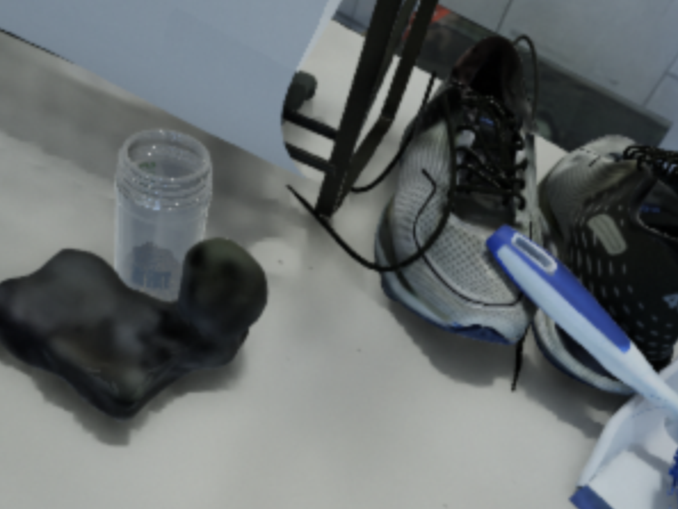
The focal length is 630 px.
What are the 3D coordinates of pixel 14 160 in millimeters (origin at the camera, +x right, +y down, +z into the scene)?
(-221, -63, 426)

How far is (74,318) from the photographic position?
31.2 centimetres

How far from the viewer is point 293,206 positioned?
1.541 feet

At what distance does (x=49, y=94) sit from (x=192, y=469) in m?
0.334

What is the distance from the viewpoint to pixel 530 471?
13.96 inches

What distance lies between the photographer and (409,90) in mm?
656

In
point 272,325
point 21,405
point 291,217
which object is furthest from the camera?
point 291,217

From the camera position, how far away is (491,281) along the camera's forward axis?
0.385 metres

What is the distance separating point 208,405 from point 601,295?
24.3 centimetres

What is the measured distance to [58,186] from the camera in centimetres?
42.0

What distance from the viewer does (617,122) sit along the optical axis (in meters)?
1.608

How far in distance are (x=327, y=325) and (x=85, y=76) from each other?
0.305 meters

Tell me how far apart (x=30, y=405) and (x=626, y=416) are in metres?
0.321

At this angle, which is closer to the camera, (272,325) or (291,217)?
(272,325)

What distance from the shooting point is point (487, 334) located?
373 millimetres

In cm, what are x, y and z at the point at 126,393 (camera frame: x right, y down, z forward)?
(-9.8, 6.5, 28.6)
